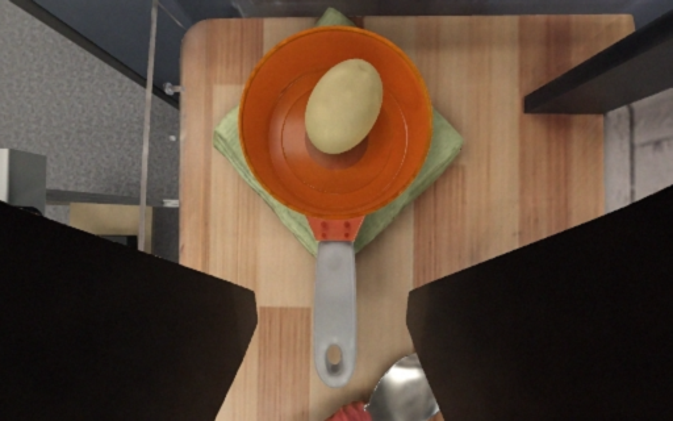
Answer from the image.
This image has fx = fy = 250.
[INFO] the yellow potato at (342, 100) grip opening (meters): 0.032
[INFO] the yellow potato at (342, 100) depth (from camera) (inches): 4.3
